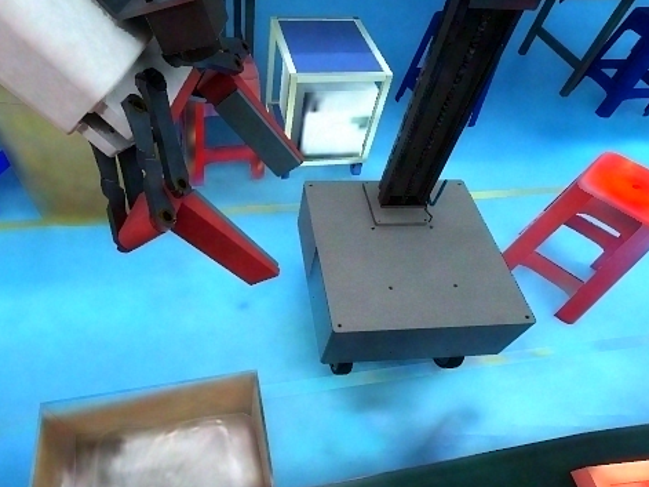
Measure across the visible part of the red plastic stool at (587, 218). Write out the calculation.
Real span ≈ 32.1 cm
Endpoints: (562, 191), (633, 265)
Apparent span = sqrt((633 - 562)^2 + (265 - 191)^2) = 103 px
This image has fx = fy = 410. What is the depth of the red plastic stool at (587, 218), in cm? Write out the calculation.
Depth = focal length * real span / apparent span = 410 * 32.1 / 103 = 127.8 cm
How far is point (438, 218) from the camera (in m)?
1.292
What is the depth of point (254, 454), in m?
0.818
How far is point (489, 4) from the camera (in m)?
0.773
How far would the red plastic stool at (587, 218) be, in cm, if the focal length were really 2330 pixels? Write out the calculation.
Depth = focal length * real span / apparent span = 2330 * 32.1 / 103 = 726.1 cm
